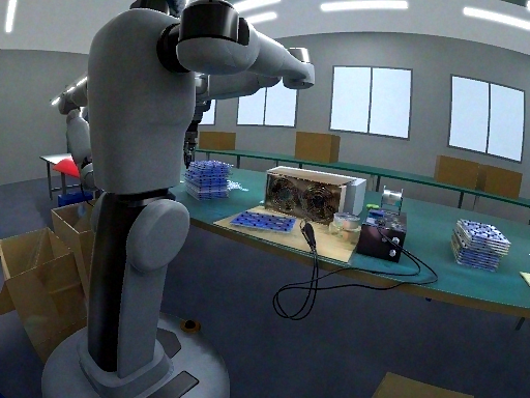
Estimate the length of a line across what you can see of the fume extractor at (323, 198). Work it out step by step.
Physical size: about 35.7 cm
Endpoints: (263, 189), (363, 204)
Apparent size = sqrt((363 - 263)^2 + (204 - 189)^2) = 101 px
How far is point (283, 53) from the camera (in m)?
0.483
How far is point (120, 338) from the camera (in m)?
0.431
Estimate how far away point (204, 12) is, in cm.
30.3
